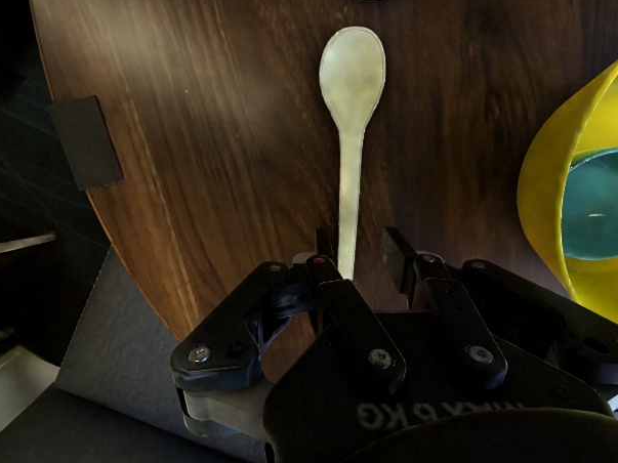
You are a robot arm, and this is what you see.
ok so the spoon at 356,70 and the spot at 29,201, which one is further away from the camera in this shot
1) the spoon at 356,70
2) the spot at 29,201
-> 2
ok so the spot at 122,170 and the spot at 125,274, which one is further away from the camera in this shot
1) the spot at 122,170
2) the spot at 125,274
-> 2
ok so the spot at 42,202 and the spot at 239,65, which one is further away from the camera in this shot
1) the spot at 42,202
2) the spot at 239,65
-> 1
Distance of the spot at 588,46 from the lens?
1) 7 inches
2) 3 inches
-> 1
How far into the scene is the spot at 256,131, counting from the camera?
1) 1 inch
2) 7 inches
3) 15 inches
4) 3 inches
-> 2
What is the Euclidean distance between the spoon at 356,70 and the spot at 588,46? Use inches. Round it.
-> 5 inches
